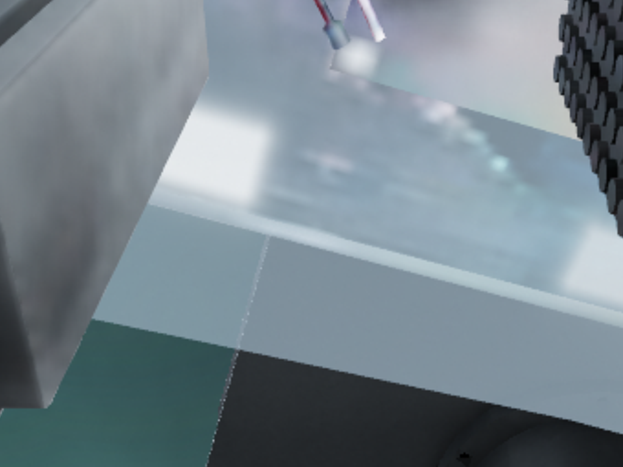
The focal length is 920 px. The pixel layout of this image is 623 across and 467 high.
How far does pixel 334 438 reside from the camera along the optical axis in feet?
1.833

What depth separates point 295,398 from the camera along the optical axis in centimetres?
54.5

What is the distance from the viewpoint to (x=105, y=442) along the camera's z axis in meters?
1.111

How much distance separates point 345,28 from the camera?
0.141 metres

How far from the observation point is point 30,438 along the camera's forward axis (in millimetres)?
1117

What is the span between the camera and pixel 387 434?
554 millimetres

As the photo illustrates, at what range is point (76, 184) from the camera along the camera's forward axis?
6.5cm

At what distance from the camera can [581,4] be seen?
94mm
